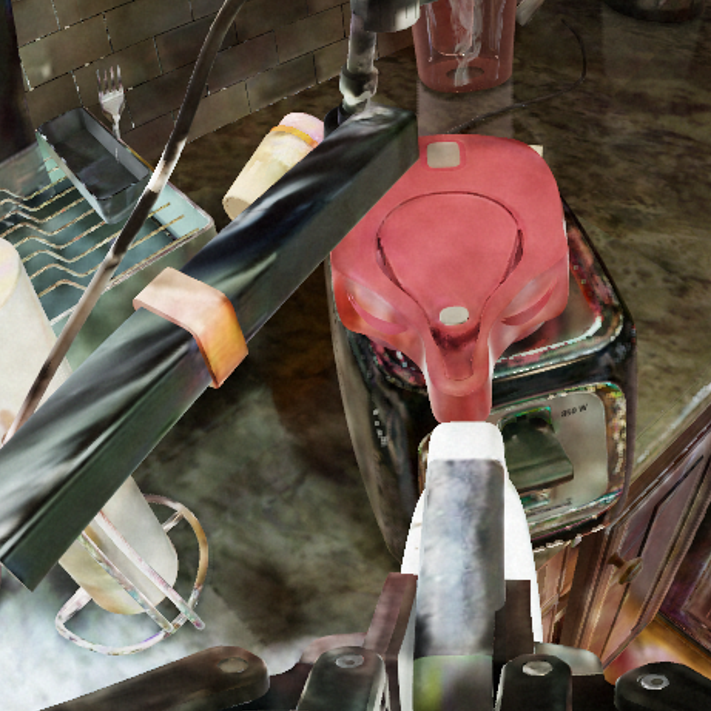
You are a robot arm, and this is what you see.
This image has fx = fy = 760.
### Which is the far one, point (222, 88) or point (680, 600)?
Point (680, 600).

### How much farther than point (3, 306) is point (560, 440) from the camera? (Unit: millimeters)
110 millimeters.

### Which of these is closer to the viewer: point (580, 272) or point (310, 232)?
Point (310, 232).

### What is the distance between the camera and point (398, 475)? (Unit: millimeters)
412 millimeters.

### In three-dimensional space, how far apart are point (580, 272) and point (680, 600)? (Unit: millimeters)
936 millimeters.

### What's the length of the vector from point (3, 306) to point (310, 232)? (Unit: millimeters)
140 millimeters.

